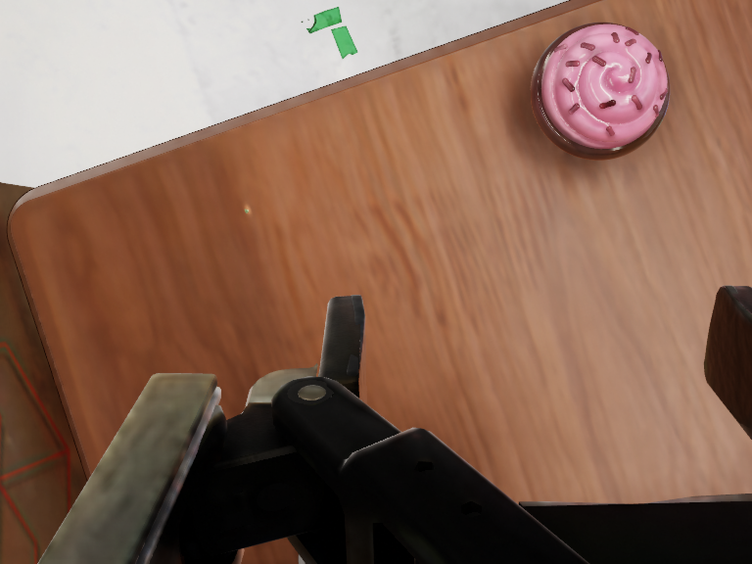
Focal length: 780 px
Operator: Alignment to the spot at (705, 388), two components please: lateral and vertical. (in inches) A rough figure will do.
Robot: right by 4, then down by 3
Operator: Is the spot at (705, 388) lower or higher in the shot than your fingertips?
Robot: lower
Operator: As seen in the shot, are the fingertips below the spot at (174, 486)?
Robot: no
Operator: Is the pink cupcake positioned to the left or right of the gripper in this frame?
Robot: right
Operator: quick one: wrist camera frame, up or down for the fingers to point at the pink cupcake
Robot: up
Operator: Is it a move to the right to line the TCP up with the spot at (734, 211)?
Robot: yes
